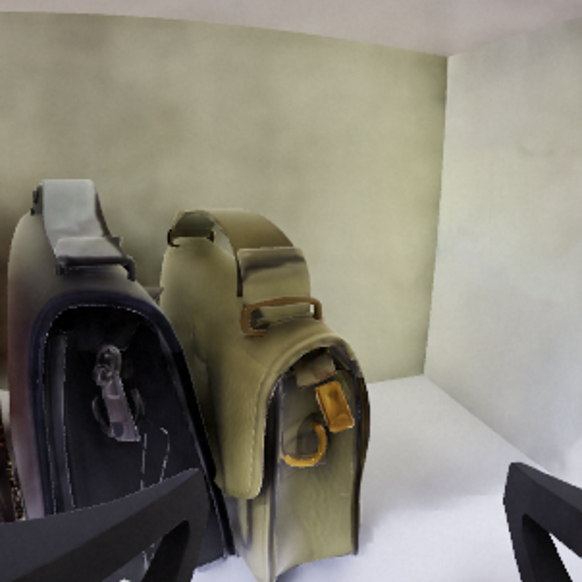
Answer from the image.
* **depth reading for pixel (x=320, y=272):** 38.8 centimetres.
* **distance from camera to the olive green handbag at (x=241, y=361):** 16.8 centimetres.
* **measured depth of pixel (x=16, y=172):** 30.6 centimetres.
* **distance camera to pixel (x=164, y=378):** 17.1 centimetres.
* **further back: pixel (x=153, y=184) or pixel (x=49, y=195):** Pixel (x=153, y=184).
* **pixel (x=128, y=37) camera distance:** 29.6 centimetres.
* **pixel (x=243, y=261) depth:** 16.7 centimetres.
